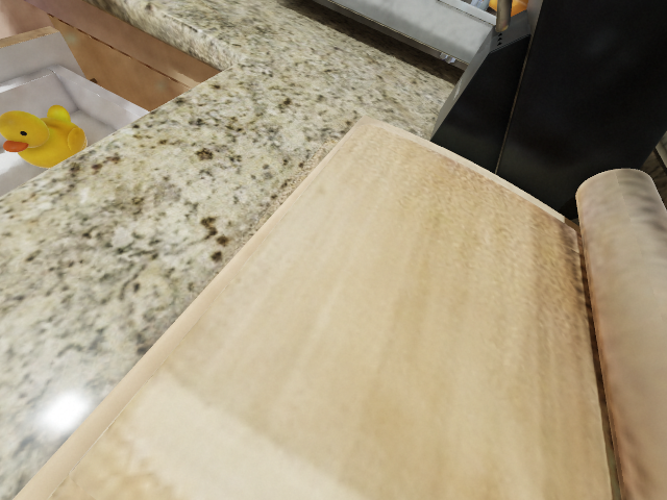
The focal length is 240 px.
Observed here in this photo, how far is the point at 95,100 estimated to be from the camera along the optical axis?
12.35 inches

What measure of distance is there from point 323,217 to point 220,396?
12.2cm

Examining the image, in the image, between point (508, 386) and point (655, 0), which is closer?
point (508, 386)

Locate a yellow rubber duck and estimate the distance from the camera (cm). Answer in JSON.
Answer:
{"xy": [51, 150], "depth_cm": 26.6}

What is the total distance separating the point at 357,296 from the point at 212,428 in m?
0.098

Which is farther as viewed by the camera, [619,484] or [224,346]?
[619,484]

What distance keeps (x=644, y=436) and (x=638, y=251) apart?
12.2 cm

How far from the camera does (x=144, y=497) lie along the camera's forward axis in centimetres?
8.5

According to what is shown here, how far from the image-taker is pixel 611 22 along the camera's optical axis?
0.197 meters

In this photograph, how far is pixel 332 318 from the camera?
0.140 m

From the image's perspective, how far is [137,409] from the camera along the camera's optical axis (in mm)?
95

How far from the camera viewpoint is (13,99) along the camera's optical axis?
275 mm

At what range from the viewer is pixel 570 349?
18.0cm

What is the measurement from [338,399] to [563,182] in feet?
1.091

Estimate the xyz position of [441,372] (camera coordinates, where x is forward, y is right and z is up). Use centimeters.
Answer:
(14.4, 6.0, -7.0)

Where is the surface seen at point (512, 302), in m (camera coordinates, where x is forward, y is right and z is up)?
(0.186, 0.125, -0.038)

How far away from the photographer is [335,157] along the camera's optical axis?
209 mm

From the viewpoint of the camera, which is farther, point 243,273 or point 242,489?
point 243,273
